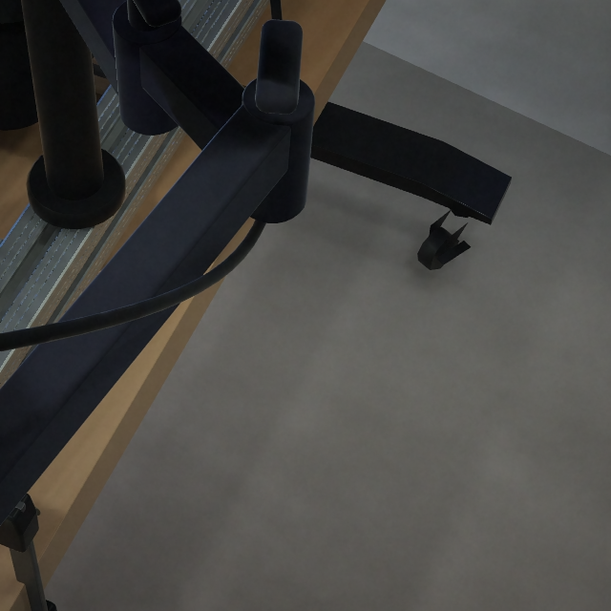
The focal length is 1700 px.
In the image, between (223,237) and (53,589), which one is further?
(53,589)

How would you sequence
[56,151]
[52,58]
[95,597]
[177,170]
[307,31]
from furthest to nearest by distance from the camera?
[95,597]
[307,31]
[177,170]
[56,151]
[52,58]

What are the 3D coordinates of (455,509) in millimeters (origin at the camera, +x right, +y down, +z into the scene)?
(160, 217, 1814)

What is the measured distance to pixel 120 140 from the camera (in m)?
0.89

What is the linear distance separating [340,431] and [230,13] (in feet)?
3.19

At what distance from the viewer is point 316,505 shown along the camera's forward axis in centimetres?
180.9

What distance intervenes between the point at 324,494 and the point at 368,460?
0.07m

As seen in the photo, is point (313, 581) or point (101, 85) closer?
point (101, 85)

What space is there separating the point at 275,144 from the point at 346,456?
1302 mm

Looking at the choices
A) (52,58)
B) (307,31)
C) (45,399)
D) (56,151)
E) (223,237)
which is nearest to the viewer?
(45,399)

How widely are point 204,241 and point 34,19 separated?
0.800 ft

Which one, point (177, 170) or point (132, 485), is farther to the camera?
point (132, 485)

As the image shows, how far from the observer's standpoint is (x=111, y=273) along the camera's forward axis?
0.53 m

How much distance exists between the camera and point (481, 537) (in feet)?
5.89

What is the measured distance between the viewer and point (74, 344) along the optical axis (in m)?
0.52

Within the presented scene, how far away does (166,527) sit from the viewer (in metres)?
1.79

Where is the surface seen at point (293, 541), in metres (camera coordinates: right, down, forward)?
(-0.012, 0.247, 1.782)

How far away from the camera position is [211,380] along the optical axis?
1894 mm

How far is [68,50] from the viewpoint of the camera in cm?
76.3

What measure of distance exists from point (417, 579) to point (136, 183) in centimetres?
94.7

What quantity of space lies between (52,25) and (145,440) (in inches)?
44.56

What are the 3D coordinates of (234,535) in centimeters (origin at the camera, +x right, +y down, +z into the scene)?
(-7.5, 24.1, 178.4)

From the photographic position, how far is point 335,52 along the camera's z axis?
3.218ft
